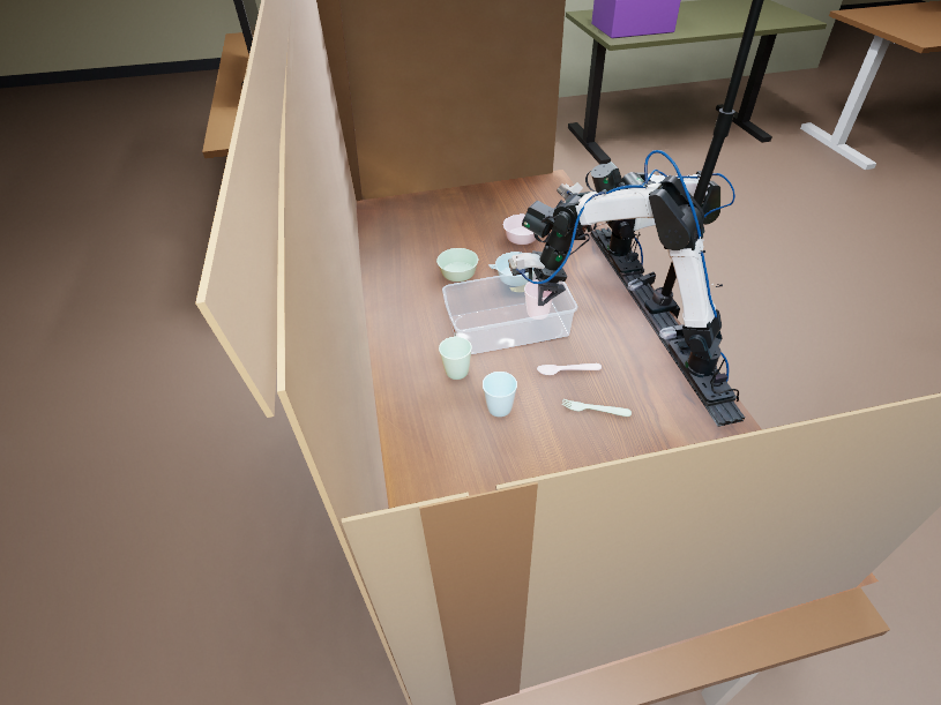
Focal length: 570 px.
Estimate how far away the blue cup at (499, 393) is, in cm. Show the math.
Physical size ≈ 10.1 cm
Endpoints: (499, 371), (499, 416)
Size in pixels = 416 - 371 = 45 px
Depth = focal length × physical size / size in pixels = 570 × 10.1 / 45 = 127.9 cm
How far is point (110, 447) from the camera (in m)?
2.143
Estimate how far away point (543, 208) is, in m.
1.327
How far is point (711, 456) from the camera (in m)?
0.530
